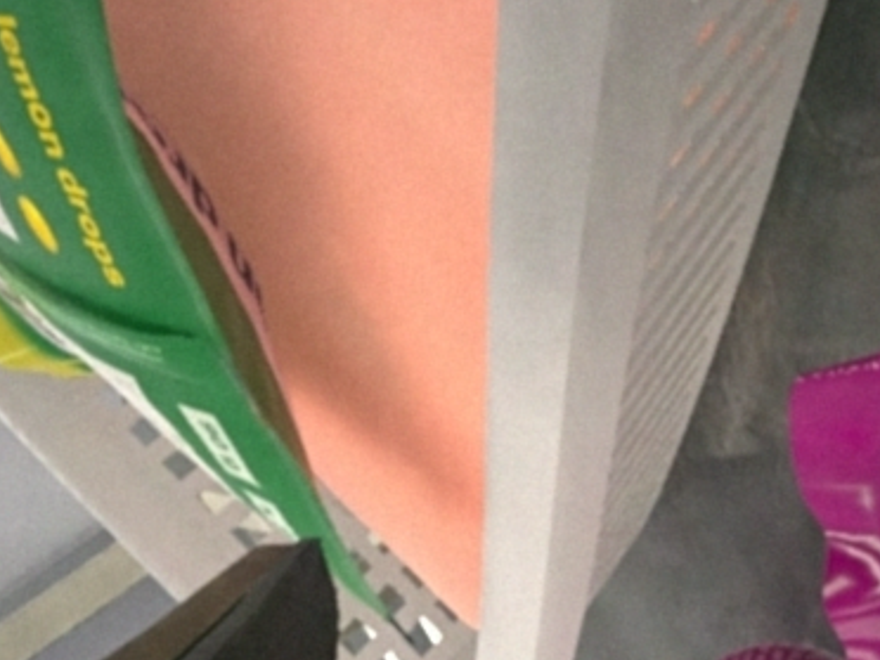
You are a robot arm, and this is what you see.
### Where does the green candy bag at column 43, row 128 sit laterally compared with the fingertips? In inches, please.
3.7 inches to the left

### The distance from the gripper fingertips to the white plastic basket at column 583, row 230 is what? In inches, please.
1.1 inches

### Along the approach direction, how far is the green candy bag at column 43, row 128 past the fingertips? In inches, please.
4.0 inches

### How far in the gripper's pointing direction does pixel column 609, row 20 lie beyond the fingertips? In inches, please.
0.9 inches

